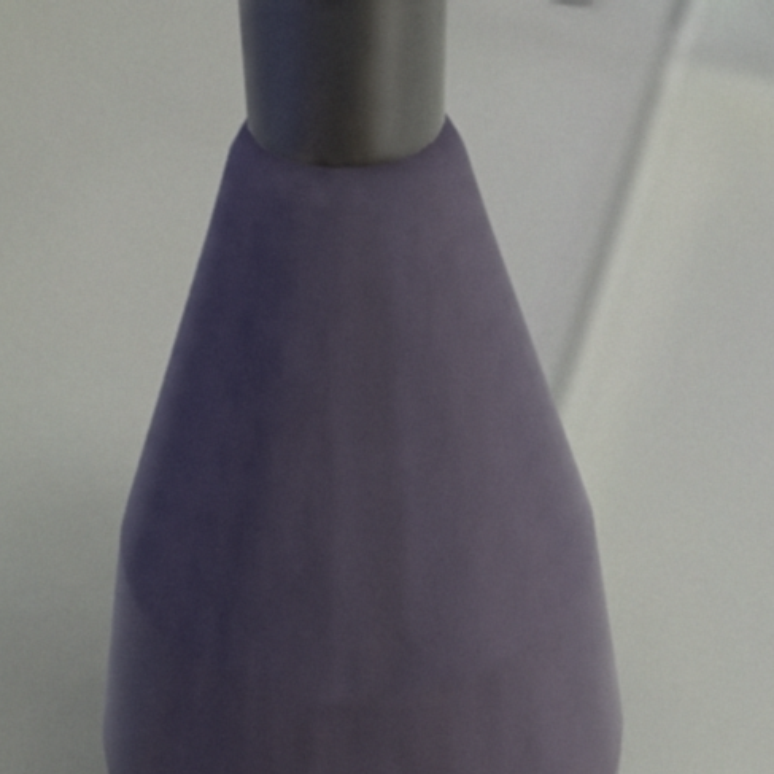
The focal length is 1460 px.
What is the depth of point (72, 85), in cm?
24.1
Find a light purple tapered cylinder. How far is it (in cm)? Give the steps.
Pixel: (363, 719)
Edge pixels: (125, 508), (592, 508)
Size in the image = 592 - 125 = 467 px
True size ~ 1.6 cm
Distance from the camera = focal length * true size / size in the image = 1460 * 1.6 / 467 = 5.0 cm
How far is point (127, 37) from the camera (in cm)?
24.5
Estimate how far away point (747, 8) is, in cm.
25.3
